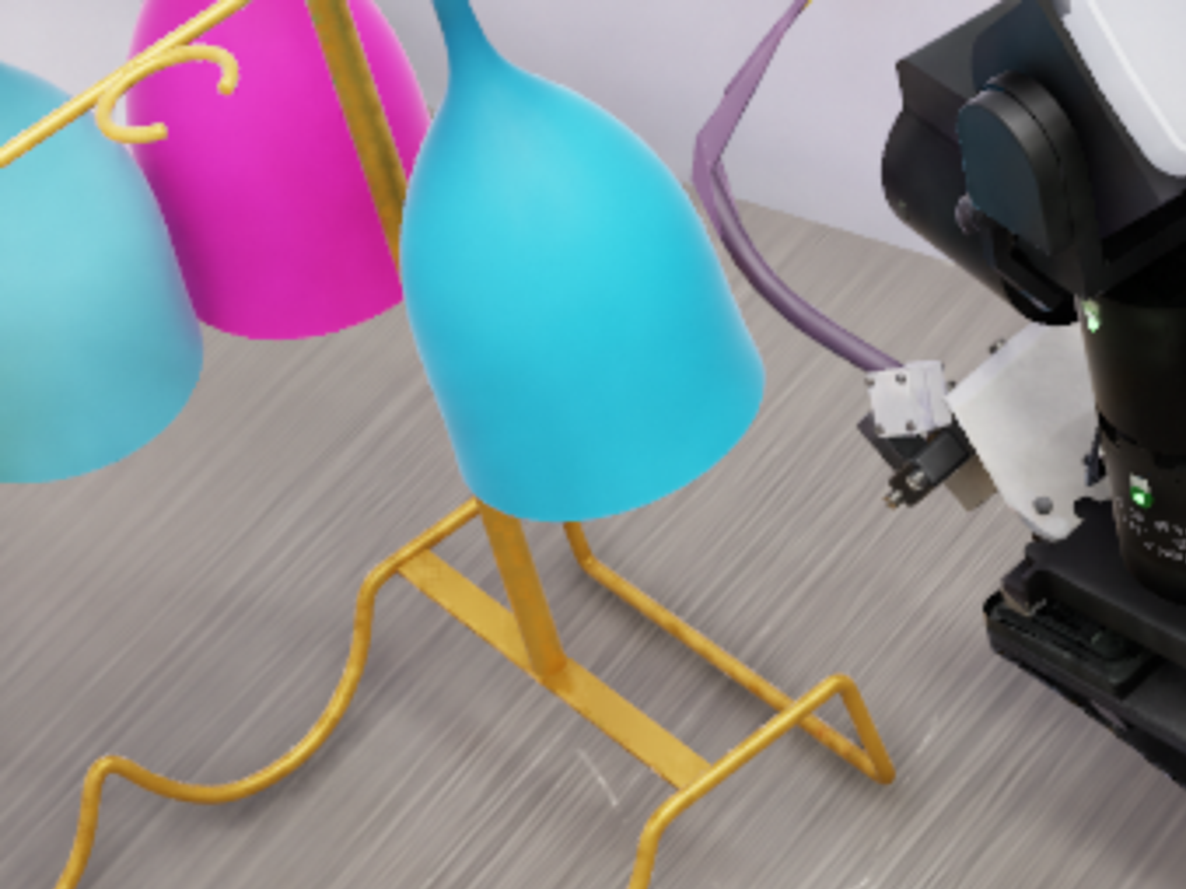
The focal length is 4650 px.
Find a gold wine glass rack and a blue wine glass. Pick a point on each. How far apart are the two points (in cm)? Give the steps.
Gold wine glass rack: at (495, 624), depth: about 134.1 cm
Blue wine glass: at (582, 369), depth: about 114.1 cm
Offset in the image plane: about 7.6 cm
Depth offset = 134.1 - 114.1 = 20.0 cm
Total distance = sqrt(offset in the image plane^2 + depth offset^2) = sqrt(7.6^2 + 20.0^2) = 21.4 cm
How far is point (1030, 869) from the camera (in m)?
1.294
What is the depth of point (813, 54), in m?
1.548
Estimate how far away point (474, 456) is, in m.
1.173
